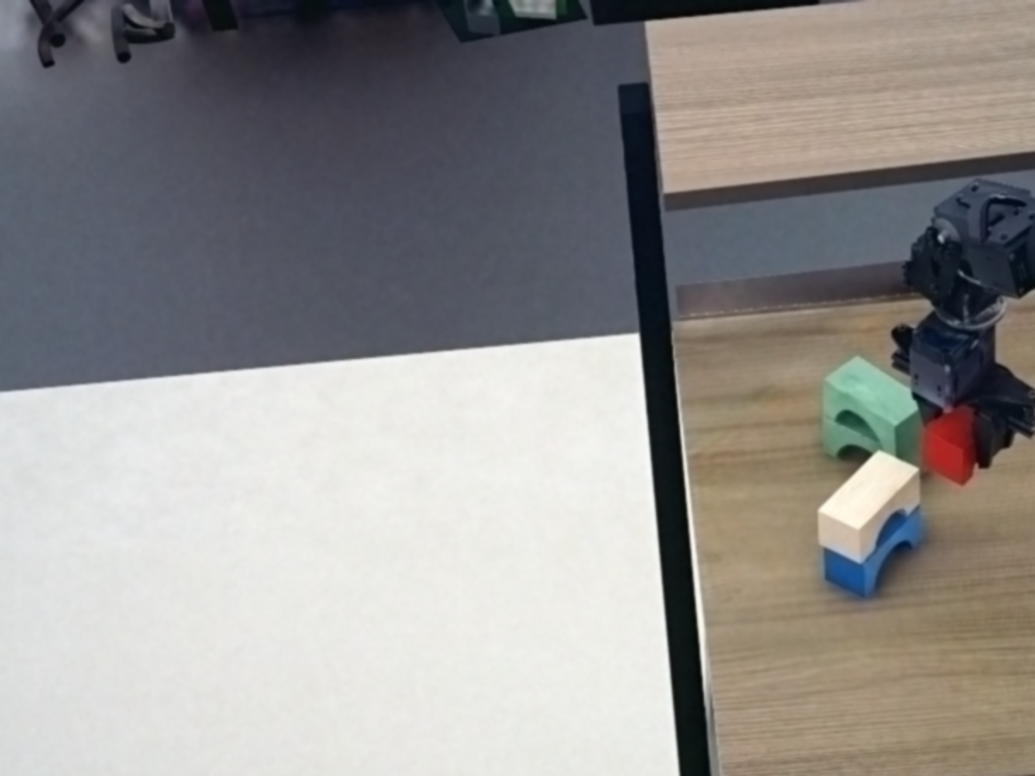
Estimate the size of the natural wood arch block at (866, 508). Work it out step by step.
Physical size ≈ 7.0 cm
Opposite edges: (828, 548), (911, 464)
Size in the image = √((911 − 828)² + (548 − 464)²) = 118 px
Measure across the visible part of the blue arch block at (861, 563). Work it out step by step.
Physical size ≈ 6.4 cm
Opposite edges: (828, 580), (920, 534)
Size in the image = √((920 − 828)² + (580 − 534)²) = 103 px
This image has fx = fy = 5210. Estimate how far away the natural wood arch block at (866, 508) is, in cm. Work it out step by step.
Distance from the camera = focal length × physical size ÷ size in the image = 5210 × 7.0 ÷ 118 = 309.1 cm
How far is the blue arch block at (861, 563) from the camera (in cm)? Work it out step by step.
Distance from the camera = focal length × physical size ÷ size in the image = 5210 × 6.4 ÷ 103 = 323.7 cm
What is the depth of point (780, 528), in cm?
311.1
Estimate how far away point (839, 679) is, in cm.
301.8
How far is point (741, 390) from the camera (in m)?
3.201
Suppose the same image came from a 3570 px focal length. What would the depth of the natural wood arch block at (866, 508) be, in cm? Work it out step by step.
Distance from the camera = focal length × physical size ÷ size in the image = 3570 × 7.0 ÷ 118 = 211.8 cm
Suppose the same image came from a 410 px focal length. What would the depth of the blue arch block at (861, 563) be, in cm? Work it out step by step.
Distance from the camera = focal length × physical size ÷ size in the image = 410 × 6.4 ÷ 103 = 25.5 cm
